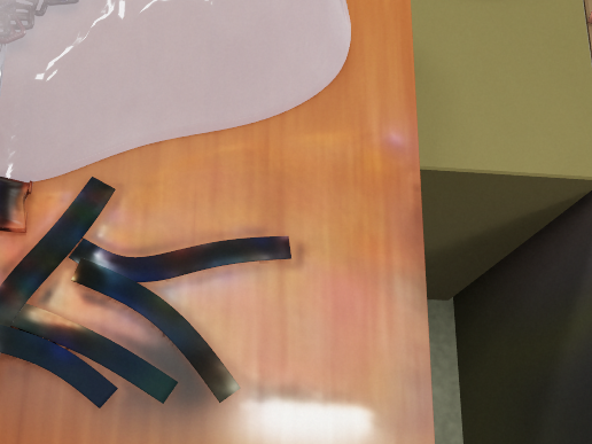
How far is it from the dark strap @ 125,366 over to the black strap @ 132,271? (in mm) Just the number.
75
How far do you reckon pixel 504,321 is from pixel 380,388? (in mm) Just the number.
667
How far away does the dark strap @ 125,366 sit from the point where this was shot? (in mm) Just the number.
653
